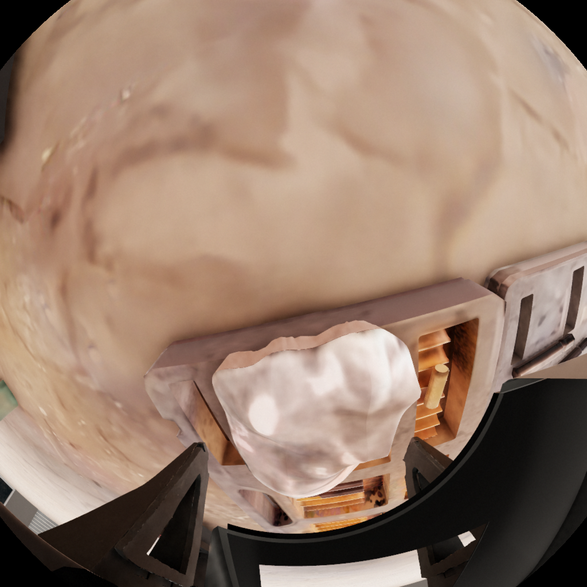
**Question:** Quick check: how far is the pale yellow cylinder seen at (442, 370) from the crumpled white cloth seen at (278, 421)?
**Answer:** Approx. 8.6cm.

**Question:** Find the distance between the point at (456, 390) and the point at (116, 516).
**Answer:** Approx. 17.5cm.

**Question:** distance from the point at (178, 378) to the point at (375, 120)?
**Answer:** Approx. 15.4cm.

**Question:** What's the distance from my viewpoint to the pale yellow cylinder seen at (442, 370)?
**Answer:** Approx. 10.9cm.

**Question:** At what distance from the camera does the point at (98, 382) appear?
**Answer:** Approx. 15.2cm.

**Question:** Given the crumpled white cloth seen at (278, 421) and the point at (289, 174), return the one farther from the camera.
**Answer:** The point at (289, 174).

